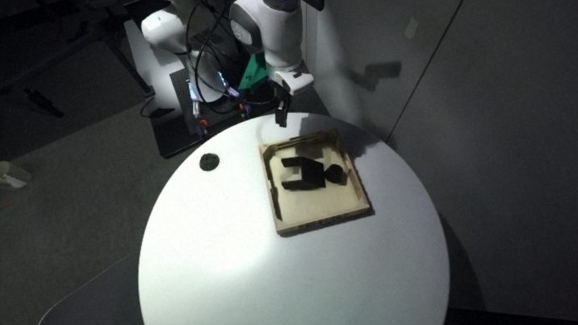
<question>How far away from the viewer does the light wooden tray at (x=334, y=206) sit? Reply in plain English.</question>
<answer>Somewhere near 0.760 m.</answer>
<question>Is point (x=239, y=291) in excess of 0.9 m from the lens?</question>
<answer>No</answer>
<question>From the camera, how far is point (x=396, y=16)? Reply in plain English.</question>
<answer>About 1.046 m from the camera.</answer>
